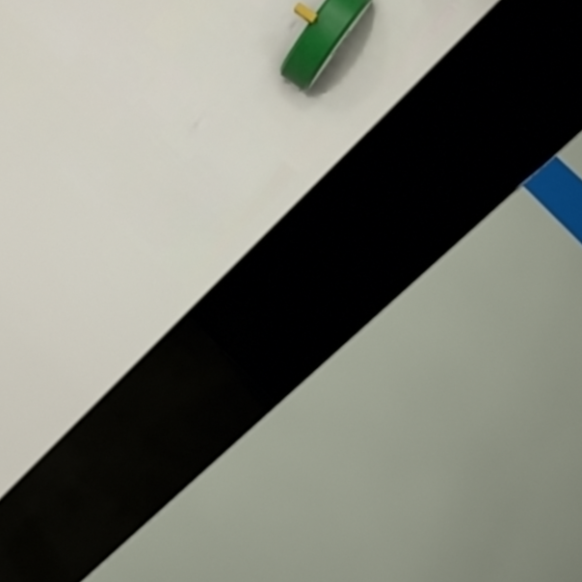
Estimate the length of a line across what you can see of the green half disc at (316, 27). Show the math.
Actual span ≈ 4.0 cm
Opposite edges: (293, 11), (339, 43)
Span in pixels = √((339 − 293)² + (43 − 11)²) = 56 px
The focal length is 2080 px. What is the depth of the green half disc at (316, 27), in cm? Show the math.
Depth = focal length × actual span ÷ span in pixels = 2080 × 4.0 ÷ 56 = 148.6 cm
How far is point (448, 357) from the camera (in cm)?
153.0
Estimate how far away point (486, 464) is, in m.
1.53
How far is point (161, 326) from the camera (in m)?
1.55
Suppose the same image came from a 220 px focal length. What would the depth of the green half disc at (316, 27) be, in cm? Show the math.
Depth = focal length × actual span ÷ span in pixels = 220 × 4.0 ÷ 56 = 15.7 cm
